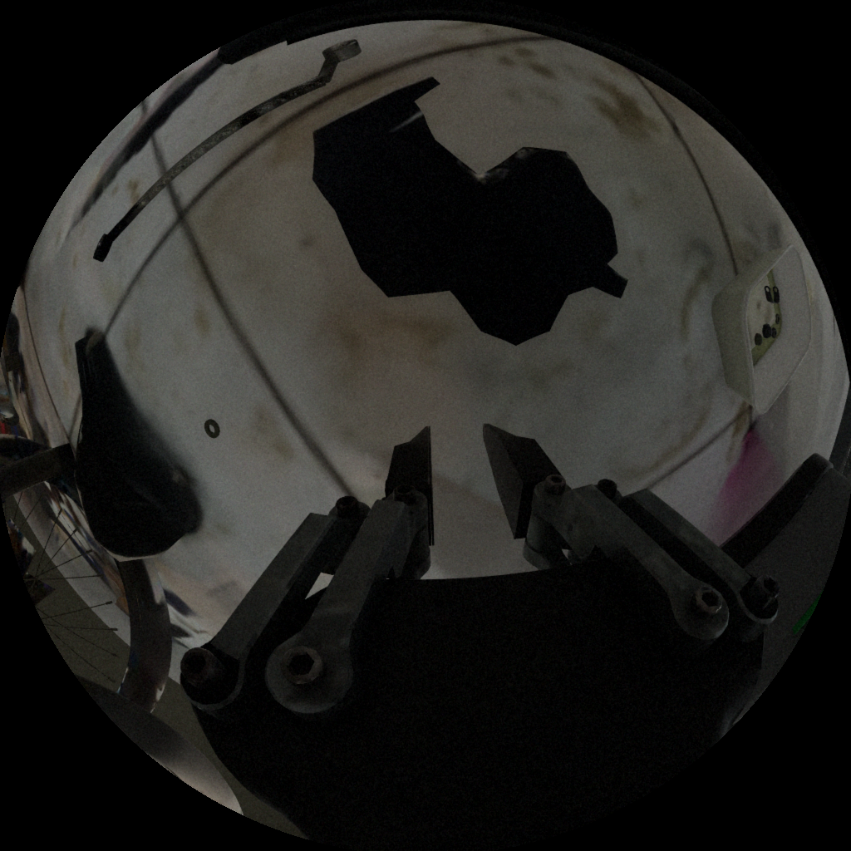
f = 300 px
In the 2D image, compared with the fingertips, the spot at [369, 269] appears higher.
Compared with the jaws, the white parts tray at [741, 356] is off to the right.
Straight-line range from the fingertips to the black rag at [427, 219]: 5.0 in.
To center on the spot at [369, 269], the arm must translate left.
